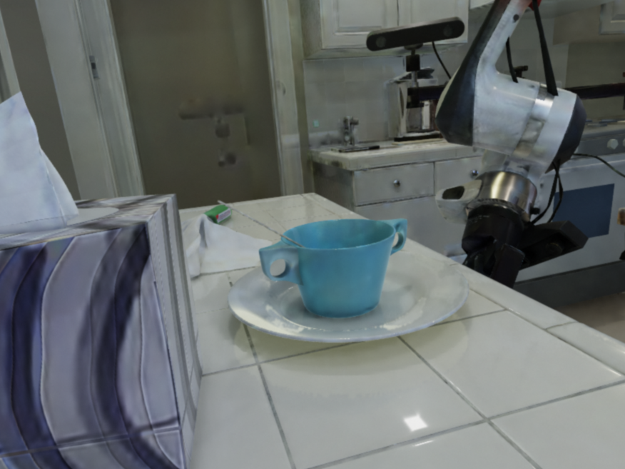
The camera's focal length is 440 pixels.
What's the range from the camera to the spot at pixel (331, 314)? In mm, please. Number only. 364
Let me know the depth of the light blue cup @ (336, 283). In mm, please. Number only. 348
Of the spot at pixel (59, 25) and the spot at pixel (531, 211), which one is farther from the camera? spot at pixel (59, 25)
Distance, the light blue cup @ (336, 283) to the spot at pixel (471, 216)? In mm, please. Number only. 358
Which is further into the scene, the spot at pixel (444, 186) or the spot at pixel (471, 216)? spot at pixel (444, 186)
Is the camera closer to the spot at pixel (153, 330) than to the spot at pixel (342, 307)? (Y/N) Y
